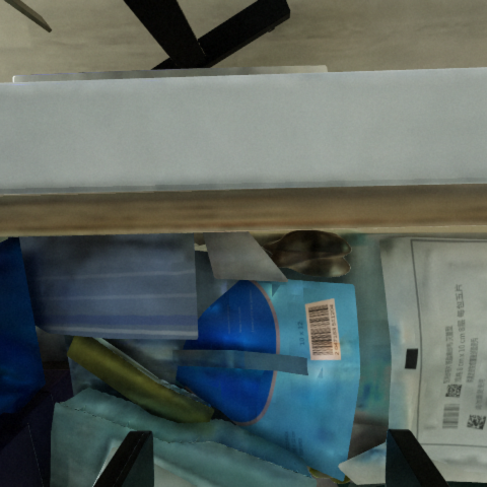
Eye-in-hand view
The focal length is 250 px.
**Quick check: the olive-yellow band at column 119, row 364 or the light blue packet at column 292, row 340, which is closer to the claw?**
light blue packet

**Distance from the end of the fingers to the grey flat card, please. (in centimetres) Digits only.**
7.5

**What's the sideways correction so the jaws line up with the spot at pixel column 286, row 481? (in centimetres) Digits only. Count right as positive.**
1.0

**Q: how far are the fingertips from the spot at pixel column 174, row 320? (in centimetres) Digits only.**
6.0

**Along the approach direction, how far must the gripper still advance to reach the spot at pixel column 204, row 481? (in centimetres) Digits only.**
3.5

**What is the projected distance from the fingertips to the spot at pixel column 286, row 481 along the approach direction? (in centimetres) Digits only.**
3.1

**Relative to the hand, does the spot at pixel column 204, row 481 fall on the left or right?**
left

